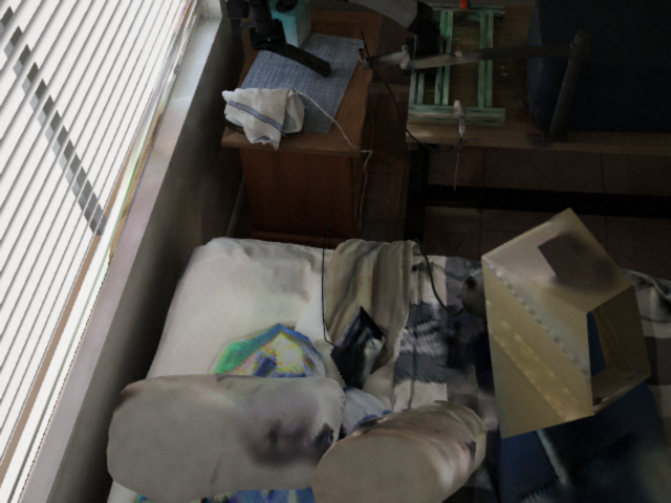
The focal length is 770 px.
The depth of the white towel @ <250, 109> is two hundred twenty-eight centimetres.
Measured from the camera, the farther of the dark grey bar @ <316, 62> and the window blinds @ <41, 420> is the dark grey bar.
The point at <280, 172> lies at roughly two hundred forty-nine centimetres from the camera.
